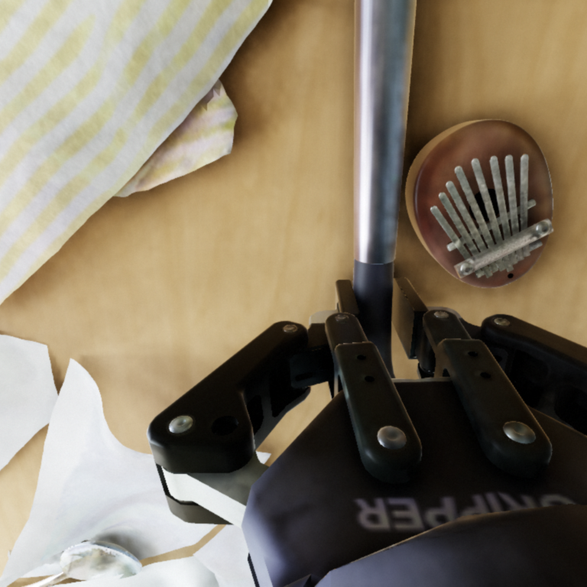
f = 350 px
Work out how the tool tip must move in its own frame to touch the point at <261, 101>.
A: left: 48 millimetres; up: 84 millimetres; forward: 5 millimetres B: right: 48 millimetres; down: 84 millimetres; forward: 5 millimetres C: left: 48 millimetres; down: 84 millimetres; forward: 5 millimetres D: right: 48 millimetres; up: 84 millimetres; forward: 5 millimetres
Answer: A
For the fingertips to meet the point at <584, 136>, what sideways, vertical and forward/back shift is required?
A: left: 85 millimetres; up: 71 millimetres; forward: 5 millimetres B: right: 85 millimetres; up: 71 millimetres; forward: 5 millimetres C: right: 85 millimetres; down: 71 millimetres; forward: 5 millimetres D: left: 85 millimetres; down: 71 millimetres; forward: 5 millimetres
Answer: B
